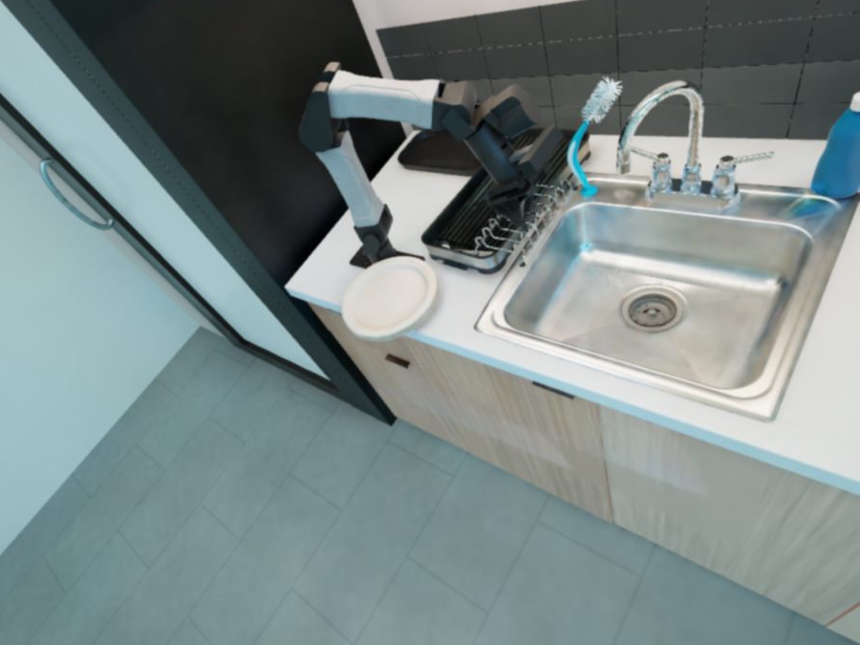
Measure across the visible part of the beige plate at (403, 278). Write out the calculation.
Physical size ≈ 22.0 cm
Edges: (343, 319), (434, 273)
Size in pixels = √((434 - 343)² + (319 - 273)²) = 102 px
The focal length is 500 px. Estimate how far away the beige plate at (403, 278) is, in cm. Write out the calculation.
Depth = focal length × physical size / size in pixels = 500 × 22.0 / 102 = 107.8 cm
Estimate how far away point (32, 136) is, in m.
1.622
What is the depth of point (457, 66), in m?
1.247
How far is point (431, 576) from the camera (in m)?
1.579
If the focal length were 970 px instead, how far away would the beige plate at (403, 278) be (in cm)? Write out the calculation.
Depth = focal length × physical size / size in pixels = 970 × 22.0 / 102 = 209.2 cm
